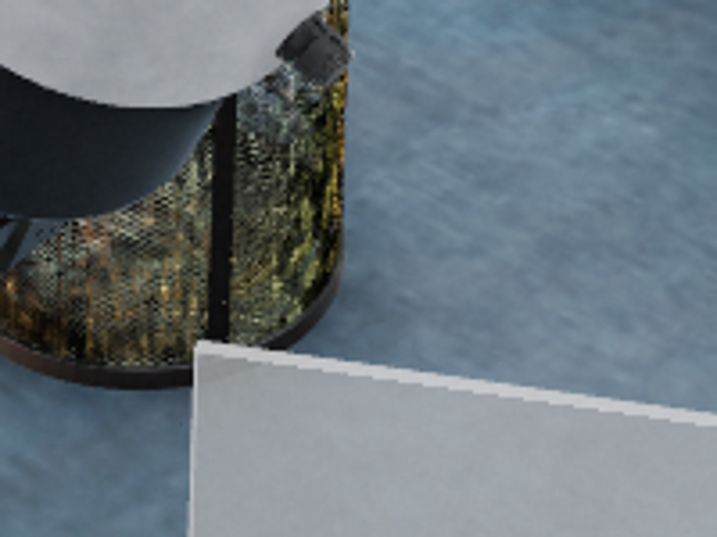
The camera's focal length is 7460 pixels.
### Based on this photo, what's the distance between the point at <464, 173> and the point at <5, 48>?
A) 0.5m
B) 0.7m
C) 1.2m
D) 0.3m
D

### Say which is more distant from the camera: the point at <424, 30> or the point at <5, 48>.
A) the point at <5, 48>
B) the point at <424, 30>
B

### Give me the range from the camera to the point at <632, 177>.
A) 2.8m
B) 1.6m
B

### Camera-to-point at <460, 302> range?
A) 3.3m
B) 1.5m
B

